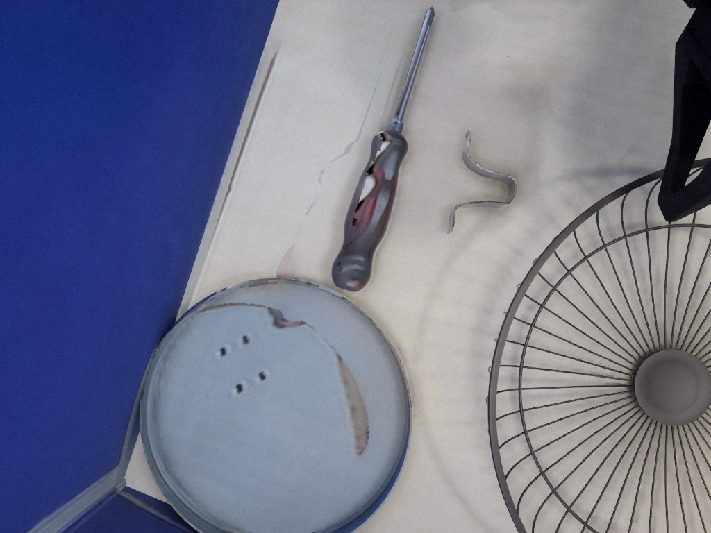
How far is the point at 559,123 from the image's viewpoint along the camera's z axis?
0.31 m

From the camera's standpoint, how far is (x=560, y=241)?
0.23 m

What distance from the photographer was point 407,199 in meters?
0.31

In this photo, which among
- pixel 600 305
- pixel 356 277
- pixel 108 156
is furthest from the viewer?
pixel 600 305

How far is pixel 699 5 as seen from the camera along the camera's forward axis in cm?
13.8

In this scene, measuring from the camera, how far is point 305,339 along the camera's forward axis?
0.31 m

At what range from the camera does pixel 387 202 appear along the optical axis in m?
0.28

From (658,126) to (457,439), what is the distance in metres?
0.28

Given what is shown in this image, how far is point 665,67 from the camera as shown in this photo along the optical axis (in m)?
0.30

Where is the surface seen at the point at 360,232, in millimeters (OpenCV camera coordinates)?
(3, -23, 280)

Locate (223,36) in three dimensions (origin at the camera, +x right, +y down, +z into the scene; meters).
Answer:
(-0.083, -0.146, 0.258)

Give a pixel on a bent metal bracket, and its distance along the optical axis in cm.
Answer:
(505, 179), 29.8 cm

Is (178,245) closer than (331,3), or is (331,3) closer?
(178,245)

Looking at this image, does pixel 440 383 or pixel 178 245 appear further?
pixel 440 383

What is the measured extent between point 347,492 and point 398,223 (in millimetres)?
204

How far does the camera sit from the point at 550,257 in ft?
0.99

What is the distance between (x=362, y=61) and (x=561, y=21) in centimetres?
15.3

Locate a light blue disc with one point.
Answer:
(253, 442)

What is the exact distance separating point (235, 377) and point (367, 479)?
125mm
